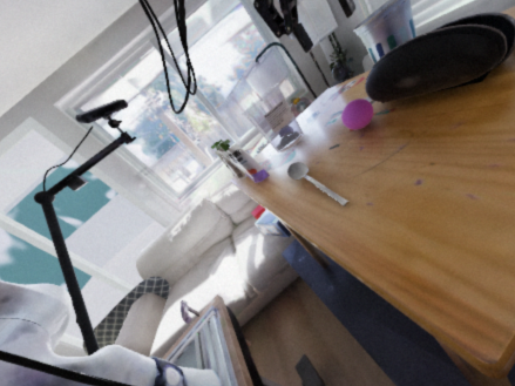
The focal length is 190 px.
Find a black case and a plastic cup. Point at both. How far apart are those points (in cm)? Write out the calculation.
Black case: at (488, 40), depth ≈ 19.5 cm
Plastic cup: at (279, 126), depth ≈ 45.1 cm
Offset across the image ≈ 19.8 cm
Depth offset = 45.1 - 19.5 = 25.6 cm
Distance = √(offset across the image² + depth offset²) = √(19.8² + 25.6²) = 32.4 cm
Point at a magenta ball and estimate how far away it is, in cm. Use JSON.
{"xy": [361, 107], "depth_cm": 29.7}
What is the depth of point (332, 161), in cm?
31.0
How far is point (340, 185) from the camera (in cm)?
25.2
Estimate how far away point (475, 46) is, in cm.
20.0
